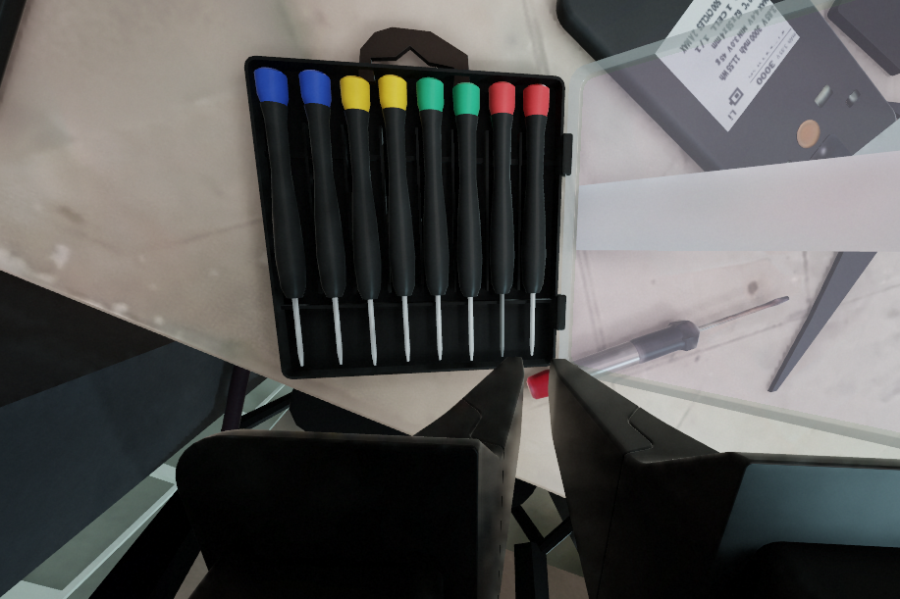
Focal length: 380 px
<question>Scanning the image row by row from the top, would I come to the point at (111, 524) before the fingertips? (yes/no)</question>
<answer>no</answer>
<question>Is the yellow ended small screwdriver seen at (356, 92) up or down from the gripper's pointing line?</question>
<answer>up</answer>
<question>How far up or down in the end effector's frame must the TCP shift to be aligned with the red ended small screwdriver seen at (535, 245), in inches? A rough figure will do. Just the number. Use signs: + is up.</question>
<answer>1</answer>
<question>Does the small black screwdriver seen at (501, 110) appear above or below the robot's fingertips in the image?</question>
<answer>above</answer>
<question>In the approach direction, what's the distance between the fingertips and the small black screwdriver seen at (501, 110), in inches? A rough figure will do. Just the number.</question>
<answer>3</answer>
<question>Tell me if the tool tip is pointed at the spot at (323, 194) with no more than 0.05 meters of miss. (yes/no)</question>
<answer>no</answer>
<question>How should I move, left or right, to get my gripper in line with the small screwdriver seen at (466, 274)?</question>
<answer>left</answer>
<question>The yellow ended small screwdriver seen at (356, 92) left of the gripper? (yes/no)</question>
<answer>yes</answer>
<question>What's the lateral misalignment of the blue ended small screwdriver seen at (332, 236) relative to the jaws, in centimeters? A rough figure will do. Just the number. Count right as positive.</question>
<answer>-8</answer>
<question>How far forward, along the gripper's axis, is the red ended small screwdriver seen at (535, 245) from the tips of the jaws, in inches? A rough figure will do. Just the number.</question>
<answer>3</answer>
